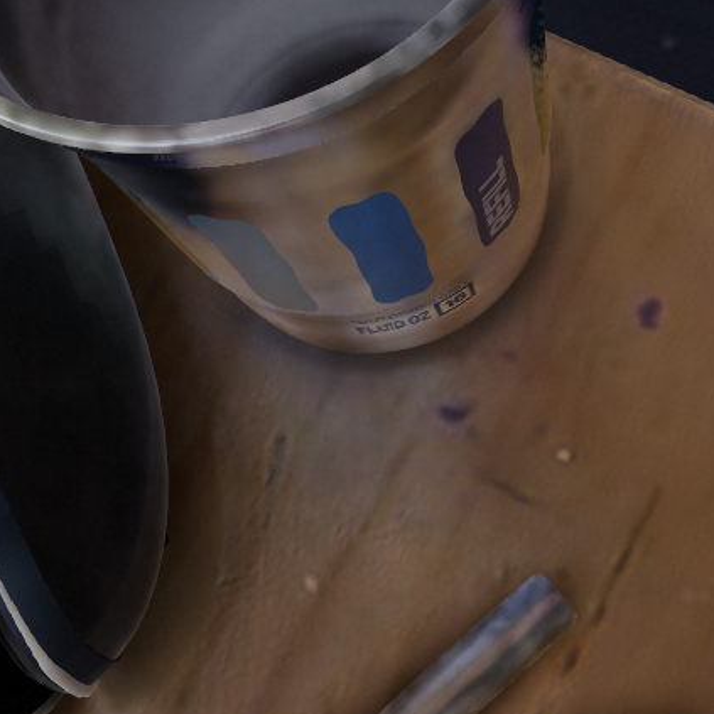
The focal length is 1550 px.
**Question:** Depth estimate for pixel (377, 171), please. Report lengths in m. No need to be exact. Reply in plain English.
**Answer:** That's 0.21 meters.

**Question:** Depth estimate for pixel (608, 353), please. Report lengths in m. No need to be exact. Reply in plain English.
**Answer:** That's 0.29 meters.

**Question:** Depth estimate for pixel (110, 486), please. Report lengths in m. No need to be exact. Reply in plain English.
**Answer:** That's 0.25 meters.

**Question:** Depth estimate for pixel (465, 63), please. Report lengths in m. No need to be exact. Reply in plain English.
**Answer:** That's 0.20 meters.

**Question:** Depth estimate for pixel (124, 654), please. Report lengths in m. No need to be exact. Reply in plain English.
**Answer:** That's 0.29 meters.

